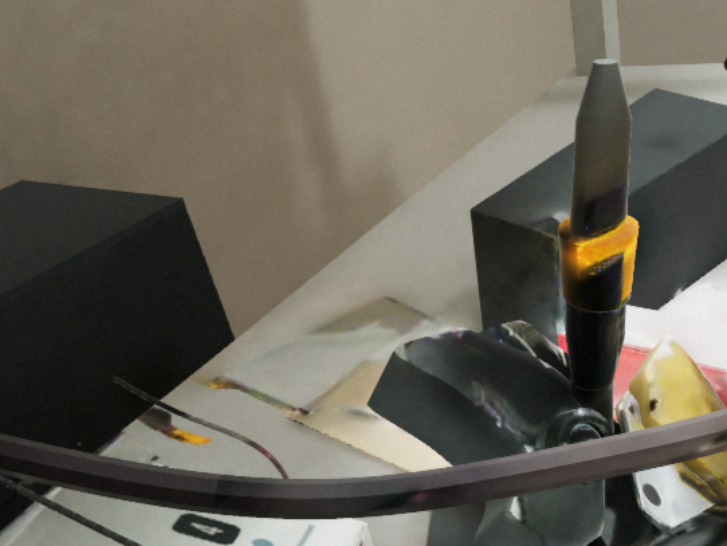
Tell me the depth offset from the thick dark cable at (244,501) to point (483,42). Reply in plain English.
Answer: In this image, point (483,42) is behind the thick dark cable at (244,501) by roughly 1.31 meters.
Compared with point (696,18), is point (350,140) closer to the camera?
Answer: yep
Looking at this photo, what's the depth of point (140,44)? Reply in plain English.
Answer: The camera depth at point (140,44) is 1.00 meters.
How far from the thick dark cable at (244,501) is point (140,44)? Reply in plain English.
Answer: The distance of point (140,44) from the thick dark cable at (244,501) is about 0.86 meters.
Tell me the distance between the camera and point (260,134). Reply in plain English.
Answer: Along the camera's viewing axis, point (260,134) is 1.15 meters out.
